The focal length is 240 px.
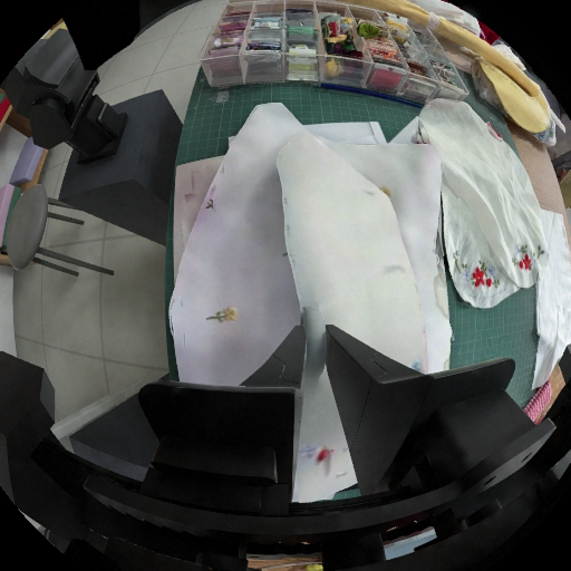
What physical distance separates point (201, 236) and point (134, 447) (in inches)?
11.07

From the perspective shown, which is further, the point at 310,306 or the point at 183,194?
the point at 183,194

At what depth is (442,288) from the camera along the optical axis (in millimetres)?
184

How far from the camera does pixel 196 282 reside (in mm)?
182

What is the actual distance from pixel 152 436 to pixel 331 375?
0.314m

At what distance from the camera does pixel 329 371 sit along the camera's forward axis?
0.094 m

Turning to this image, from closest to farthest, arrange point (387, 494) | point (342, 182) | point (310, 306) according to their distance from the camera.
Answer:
1. point (387, 494)
2. point (310, 306)
3. point (342, 182)

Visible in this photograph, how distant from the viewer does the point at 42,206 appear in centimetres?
47.5

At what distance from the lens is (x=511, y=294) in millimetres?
188

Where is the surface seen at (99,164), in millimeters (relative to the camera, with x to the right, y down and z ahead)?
(-222, -145, 201)

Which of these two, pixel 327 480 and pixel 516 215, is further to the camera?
pixel 516 215

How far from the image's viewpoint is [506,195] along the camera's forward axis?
18.5cm

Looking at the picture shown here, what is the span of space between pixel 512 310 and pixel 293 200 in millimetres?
271

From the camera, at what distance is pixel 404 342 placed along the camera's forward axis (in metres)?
0.161

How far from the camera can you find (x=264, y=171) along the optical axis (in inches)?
7.30

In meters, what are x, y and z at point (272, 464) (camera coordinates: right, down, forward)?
(-0.002, 0.032, 0.035)

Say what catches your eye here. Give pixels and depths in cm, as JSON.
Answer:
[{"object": "rounded white fabric", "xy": [512, 260], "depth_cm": 18.6}, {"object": "green cutting mat", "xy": [229, 115], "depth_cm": 19.5}, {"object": "pale flat sheet", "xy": [186, 181], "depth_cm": 18.8}]

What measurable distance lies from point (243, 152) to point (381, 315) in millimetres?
175
